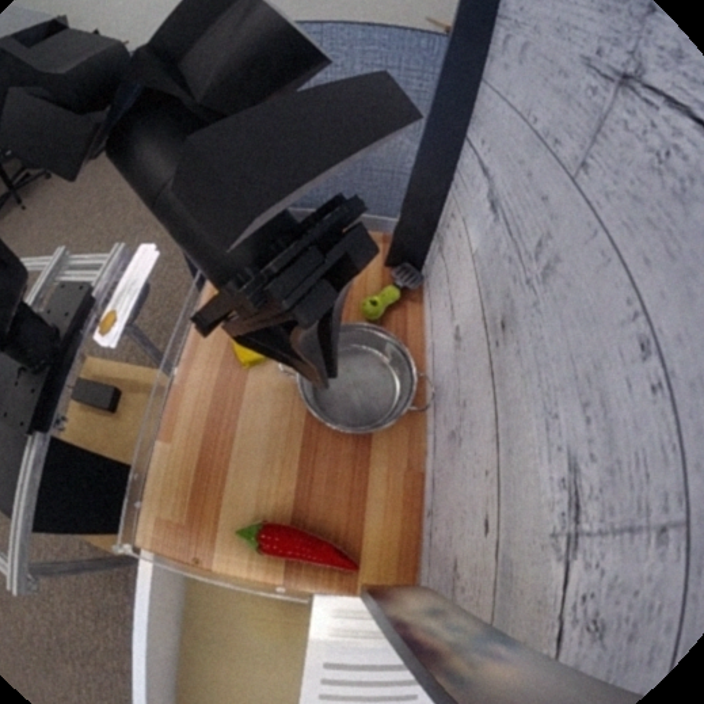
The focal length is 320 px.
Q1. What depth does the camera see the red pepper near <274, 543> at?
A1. Around 20.2 cm.

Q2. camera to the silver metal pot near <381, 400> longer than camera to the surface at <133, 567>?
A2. no

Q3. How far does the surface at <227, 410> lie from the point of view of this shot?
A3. Depth: 27.3 cm.

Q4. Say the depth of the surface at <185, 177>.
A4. Close to 6.3 cm.

